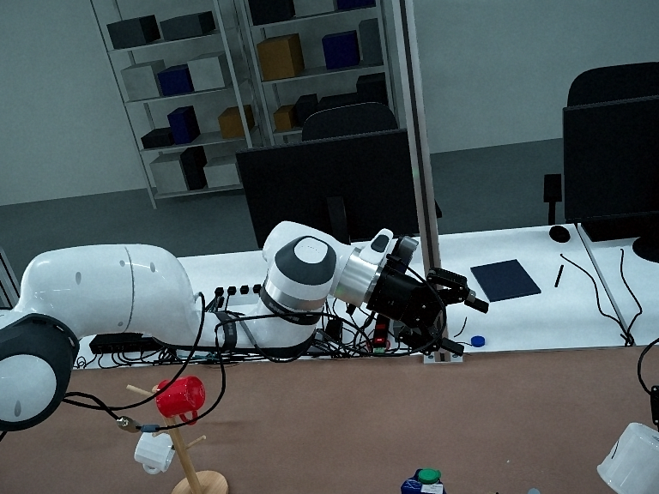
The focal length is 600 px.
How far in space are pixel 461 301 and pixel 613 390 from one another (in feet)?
2.218

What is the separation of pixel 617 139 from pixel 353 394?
1062mm

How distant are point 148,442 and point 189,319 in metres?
0.564

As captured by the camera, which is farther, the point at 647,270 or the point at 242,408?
the point at 647,270

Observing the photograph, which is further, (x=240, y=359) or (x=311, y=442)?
(x=240, y=359)

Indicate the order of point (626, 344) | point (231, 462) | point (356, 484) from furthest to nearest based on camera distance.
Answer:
1. point (626, 344)
2. point (231, 462)
3. point (356, 484)

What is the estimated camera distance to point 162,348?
5.794 ft

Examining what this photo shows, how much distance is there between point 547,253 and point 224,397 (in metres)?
1.128

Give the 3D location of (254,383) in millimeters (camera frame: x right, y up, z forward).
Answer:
(-201, -366, 1618)

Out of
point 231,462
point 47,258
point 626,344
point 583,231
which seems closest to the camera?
point 47,258

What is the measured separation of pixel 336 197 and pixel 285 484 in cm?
94.0

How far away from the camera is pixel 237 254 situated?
94.38 inches

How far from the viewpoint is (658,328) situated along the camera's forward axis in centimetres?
154.4

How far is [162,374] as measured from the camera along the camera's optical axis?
1731 mm

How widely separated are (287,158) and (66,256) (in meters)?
1.277

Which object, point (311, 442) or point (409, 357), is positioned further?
point (409, 357)

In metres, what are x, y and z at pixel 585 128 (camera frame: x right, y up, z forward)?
(0.742, 0.344, 1.753)

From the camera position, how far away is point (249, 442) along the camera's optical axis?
1421 mm

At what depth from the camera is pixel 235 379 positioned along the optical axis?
165.0 cm

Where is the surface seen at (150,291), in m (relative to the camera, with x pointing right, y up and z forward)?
(-0.213, -0.053, 0.719)

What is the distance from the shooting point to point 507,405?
4.537 ft

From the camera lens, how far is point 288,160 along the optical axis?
1928mm

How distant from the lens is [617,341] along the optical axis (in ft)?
4.998
